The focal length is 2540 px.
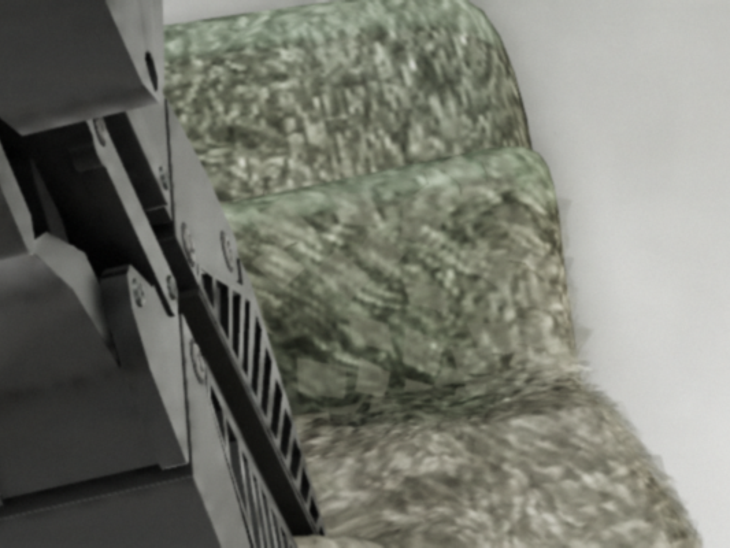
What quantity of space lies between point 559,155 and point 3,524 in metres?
0.186

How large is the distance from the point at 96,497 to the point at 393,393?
153 millimetres

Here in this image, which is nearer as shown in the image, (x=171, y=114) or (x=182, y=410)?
(x=182, y=410)

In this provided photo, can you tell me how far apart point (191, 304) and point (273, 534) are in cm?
3.2

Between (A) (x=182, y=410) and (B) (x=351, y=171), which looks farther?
(B) (x=351, y=171)

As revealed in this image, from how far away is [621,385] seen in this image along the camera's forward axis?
0.436 m

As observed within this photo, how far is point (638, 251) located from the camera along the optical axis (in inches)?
17.40

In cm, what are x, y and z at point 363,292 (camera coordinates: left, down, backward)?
(0.0, 0.3, -43.5)

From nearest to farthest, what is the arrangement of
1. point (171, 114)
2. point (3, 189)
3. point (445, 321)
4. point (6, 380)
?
point (3, 189) → point (6, 380) → point (171, 114) → point (445, 321)

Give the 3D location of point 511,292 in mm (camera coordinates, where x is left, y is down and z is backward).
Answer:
(-25, 3, -435)

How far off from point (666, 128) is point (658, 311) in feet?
0.109

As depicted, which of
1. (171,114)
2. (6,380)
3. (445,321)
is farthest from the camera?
(445,321)

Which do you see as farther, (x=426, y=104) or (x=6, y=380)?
(x=426, y=104)

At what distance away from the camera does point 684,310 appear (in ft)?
1.441

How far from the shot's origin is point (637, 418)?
435mm

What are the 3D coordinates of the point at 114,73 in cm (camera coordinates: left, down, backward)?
(2.2, -1.7, -22.0)

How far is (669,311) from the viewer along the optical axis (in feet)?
1.441

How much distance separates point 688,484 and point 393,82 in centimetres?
8.7

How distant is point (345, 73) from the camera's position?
447 millimetres

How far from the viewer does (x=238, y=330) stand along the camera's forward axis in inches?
13.06

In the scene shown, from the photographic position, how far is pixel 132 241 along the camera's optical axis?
278 millimetres

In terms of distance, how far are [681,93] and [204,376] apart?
6.70 inches

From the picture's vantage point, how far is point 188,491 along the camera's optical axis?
282 mm
